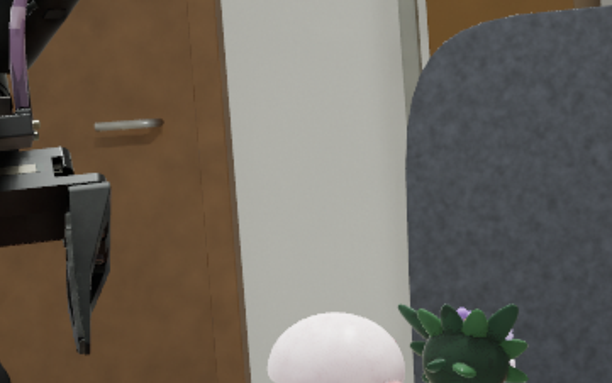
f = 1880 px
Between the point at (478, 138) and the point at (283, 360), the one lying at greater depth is the point at (478, 138).
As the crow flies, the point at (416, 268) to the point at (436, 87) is 0.20 metres.
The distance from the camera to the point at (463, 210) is 2.01 metres.
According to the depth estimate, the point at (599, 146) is 1.98 metres from the camera.
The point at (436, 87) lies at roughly 2.03 metres from the camera.
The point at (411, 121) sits 2.03 metres from the camera.
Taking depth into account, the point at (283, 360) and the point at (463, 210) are 1.37 metres apart.
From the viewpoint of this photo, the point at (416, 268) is 2.02 metres away.
